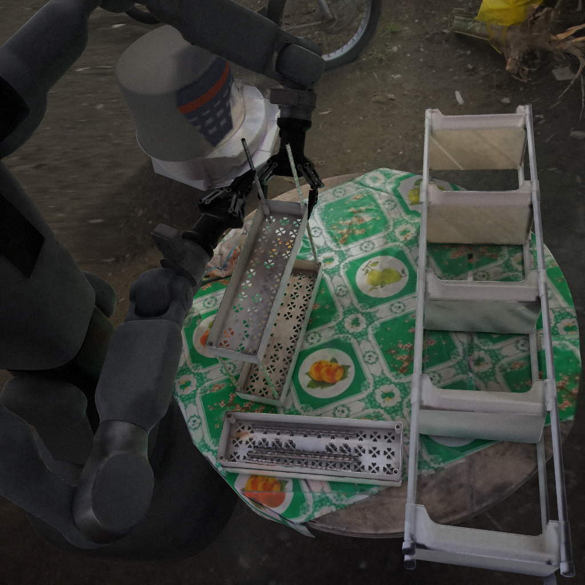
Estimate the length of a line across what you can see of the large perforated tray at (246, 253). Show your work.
Physical size ≈ 10.5 cm
Opposite edges: (233, 270), (286, 288)
Size in pixels = √((286 − 233)² + (288 − 270)²) = 56 px
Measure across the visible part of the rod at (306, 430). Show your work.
Physical size ≈ 19.9 cm
Opposite edges: (253, 427), (356, 434)
Size in pixels = √((356 − 253)² + (434 − 427)²) = 103 px
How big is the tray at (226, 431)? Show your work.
Physical size ≈ 34.3 cm
Opposite edges: (220, 437), (401, 451)
Size in pixels = √((401 − 220)² + (451 − 437)²) = 182 px
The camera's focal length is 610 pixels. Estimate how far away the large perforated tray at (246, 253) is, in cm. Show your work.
Distance from the camera = focal length × physical size ÷ size in pixels = 610 × 10.5 ÷ 56 = 114.4 cm
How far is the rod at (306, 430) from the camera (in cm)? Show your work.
Distance from the camera = focal length × physical size ÷ size in pixels = 610 × 19.9 ÷ 103 = 117.9 cm
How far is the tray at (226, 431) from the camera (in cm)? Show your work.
Distance from the camera = focal length × physical size ÷ size in pixels = 610 × 34.3 ÷ 182 = 115.0 cm
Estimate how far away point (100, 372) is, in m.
1.099
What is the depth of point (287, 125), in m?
1.174
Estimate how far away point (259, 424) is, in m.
1.188
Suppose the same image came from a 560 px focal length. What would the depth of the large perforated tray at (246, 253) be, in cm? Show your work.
Distance from the camera = focal length × physical size ÷ size in pixels = 560 × 10.5 ÷ 56 = 105.0 cm
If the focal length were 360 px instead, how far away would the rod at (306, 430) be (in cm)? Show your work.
Distance from the camera = focal length × physical size ÷ size in pixels = 360 × 19.9 ÷ 103 = 69.6 cm
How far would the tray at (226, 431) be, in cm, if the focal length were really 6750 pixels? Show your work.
Distance from the camera = focal length × physical size ÷ size in pixels = 6750 × 34.3 ÷ 182 = 1272.1 cm
